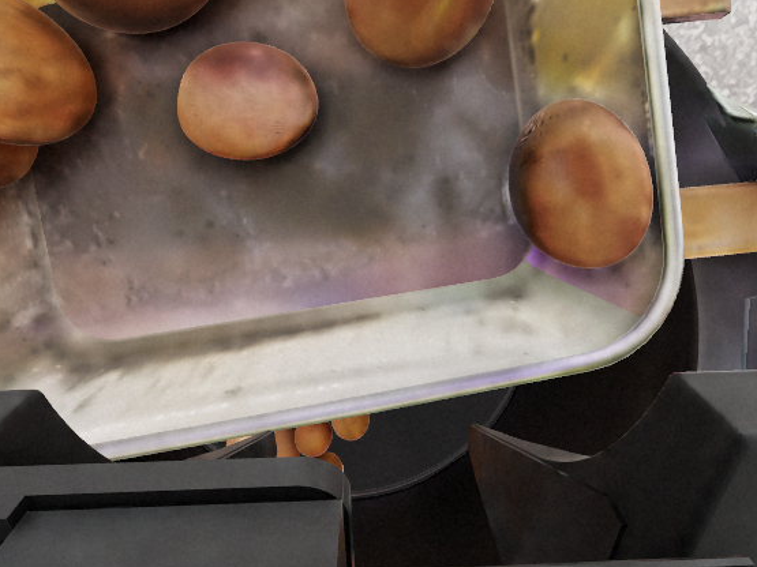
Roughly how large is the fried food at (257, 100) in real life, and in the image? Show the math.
Actual size: about 7.1 cm
Edge pixels: (177, 100), (317, 100)
Size in pixels = 317 - 177 = 140 px
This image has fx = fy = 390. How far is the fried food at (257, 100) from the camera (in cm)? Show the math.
Distance from the camera = focal length * actual size / size in pixels = 390 * 7.1 / 140 = 19.8 cm
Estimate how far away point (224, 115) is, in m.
0.198
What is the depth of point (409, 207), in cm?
23.3
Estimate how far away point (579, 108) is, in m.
0.182
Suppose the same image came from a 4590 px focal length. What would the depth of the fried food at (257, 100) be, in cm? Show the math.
Distance from the camera = focal length * actual size / size in pixels = 4590 * 7.1 / 140 = 232.8 cm
